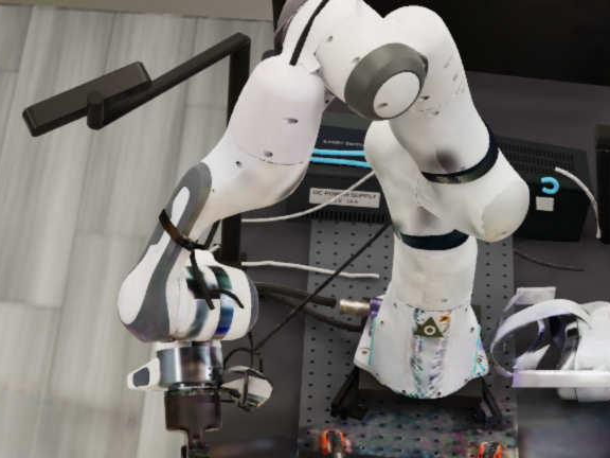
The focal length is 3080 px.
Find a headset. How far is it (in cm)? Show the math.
Location: (596, 333)
Edge pixels: (548, 386), (570, 301)
Apparent size = √((570 − 548)² + (386 − 301)²) = 88 px
Physical size ≈ 12.8 cm
Distance = focal length × physical size ÷ apparent size = 3080 × 12.8 ÷ 88 = 448.0 cm
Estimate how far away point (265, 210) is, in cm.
462.9
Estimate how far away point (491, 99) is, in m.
4.89
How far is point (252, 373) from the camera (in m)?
4.00
